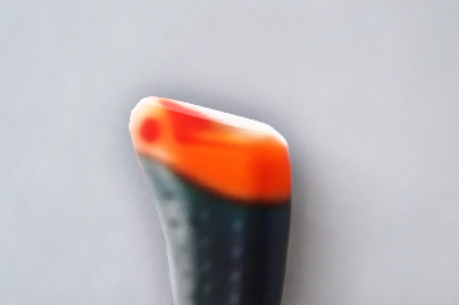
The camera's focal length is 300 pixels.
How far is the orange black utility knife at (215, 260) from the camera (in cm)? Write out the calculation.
True span ≈ 3.7 cm
Edges: (167, 271), (288, 246)
Apparent span = √((288 - 167)² + (271 - 246)²) = 124 px
Depth = focal length · true span / apparent span = 300 · 3.7 / 124 = 9.0 cm
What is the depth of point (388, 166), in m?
0.101
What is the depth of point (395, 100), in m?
0.097
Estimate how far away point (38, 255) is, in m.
0.106
